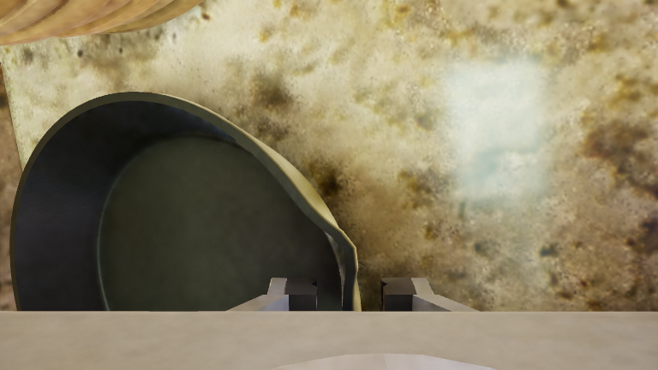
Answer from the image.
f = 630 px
Q1. How much depth separates the spot at pixel (502, 363) from the spot at pixel (345, 304), in cm?
A1. 5.3 cm

Q2. Work out whether the spot at pixel (80, 344) or the spot at pixel (369, 269) is the more distant one.
A2. the spot at pixel (369, 269)

Q3. Camera-to-spot at pixel (188, 171) range, in cm?
A3. 23.5 cm

Q4. Judging by depth only, is the spot at pixel (184, 286) nearer to the viewer than the spot at pixel (68, 355)? Answer yes or no.
A4. no

Q5. What is the direct line distance between the spot at pixel (369, 269) and the spot at pixel (184, 286), in cm?
A5. 8.1 cm

